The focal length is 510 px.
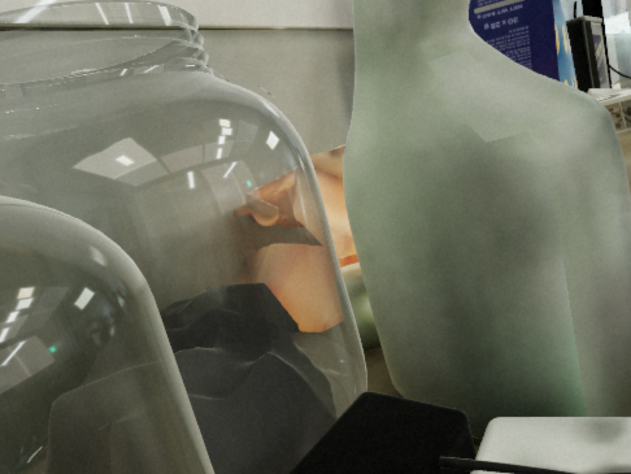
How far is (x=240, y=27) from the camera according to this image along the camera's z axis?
0.46 meters

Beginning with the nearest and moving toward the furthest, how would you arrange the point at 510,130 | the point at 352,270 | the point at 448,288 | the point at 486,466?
the point at 486,466 → the point at 510,130 → the point at 448,288 → the point at 352,270

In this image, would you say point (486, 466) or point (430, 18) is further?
point (430, 18)

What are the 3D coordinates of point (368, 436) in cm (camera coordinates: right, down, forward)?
(1.7, 6.4, 16.4)

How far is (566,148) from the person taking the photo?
0.510 feet

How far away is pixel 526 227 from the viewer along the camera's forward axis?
0.16 m

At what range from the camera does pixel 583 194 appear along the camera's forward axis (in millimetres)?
157

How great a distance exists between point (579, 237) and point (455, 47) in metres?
0.08

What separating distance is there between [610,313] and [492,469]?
0.07 m

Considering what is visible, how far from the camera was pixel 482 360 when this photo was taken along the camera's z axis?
0.18 m

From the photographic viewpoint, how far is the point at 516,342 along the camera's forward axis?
0.17 meters

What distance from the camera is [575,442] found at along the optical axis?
0.14 m

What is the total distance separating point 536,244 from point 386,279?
0.07 m

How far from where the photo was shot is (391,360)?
0.23 metres

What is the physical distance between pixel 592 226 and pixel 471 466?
8.2 cm

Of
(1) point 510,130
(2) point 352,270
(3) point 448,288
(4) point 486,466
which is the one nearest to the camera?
(4) point 486,466

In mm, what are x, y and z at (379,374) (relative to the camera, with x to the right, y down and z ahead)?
(34, 71, 265)

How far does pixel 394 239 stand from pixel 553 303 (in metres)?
0.06

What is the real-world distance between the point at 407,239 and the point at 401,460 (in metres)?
0.08

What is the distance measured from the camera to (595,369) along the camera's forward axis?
6.53 inches

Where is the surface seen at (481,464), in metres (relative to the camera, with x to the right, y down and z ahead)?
(0.044, 0.060, 0.136)

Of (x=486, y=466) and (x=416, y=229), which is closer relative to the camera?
(x=486, y=466)
